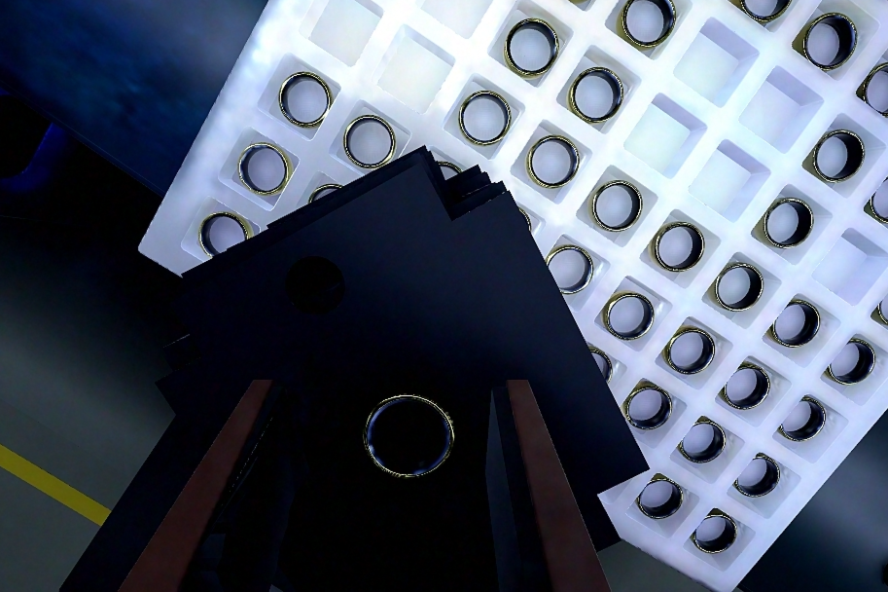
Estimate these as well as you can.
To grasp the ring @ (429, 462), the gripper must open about 23 mm.
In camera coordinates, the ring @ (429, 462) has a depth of 118 mm.
